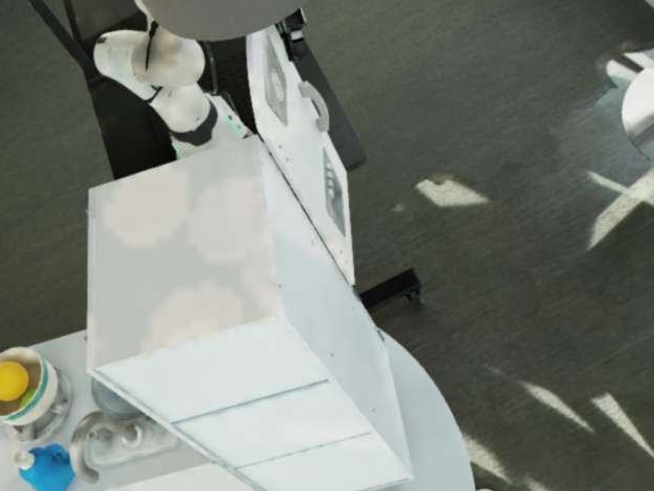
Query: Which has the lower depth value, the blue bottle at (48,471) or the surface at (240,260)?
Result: The nearer one is the surface at (240,260).
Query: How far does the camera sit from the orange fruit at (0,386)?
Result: Its depth is about 5 ft.
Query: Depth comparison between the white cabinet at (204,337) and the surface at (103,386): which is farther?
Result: The surface at (103,386), it's more distant.
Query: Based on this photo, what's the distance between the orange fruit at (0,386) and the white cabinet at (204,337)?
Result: The distance is about 2 ft.
